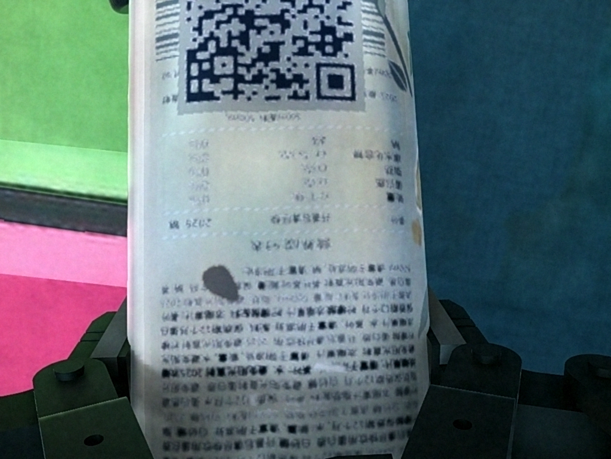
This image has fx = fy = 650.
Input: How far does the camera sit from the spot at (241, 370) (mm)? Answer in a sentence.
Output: The camera is separated from the spot at (241, 370) by 113mm.
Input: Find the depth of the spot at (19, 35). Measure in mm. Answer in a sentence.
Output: Seen from the camera, the spot at (19, 35) lies at a depth of 246mm.
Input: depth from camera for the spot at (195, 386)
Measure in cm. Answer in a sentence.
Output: The spot at (195, 386) sits 11.3cm from the camera.
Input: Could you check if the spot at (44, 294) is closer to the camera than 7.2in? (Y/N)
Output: N
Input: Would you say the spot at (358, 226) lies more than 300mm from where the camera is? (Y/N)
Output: N
